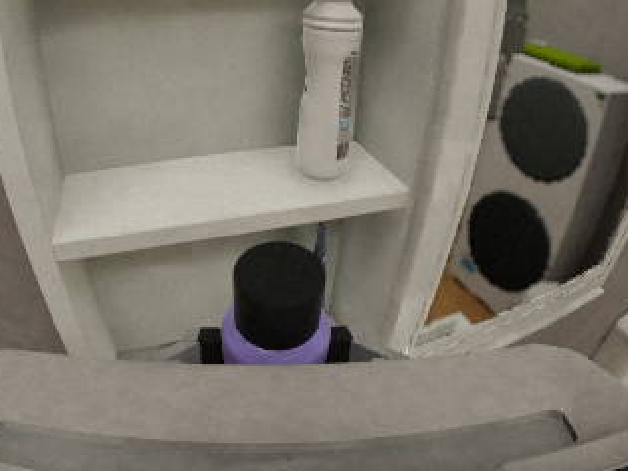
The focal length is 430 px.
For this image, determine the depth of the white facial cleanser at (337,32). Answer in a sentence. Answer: From the viewpoint of this photo, the white facial cleanser at (337,32) is 9.8 inches away.
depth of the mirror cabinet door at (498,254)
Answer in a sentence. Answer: The z-distance from the camera to the mirror cabinet door at (498,254) is 15.9 inches.
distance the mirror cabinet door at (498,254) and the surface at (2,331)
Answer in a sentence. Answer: A string stretched from the mirror cabinet door at (498,254) to the surface at (2,331) would measure 20.4 inches.
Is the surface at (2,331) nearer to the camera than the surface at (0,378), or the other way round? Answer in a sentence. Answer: In the depth comparison of the surface at (0,378) and the surface at (2,331), the closer one is the surface at (0,378).
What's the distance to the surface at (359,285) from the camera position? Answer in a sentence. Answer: The surface at (359,285) sits 16.8 inches from the camera.
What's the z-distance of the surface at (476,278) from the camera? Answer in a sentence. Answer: The camera is separated from the surface at (476,278) by 16.1 inches.
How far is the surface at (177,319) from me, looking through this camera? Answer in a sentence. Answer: The depth of the surface at (177,319) is 16.9 inches.
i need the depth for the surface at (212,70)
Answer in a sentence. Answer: The surface at (212,70) sits 11.8 inches from the camera.
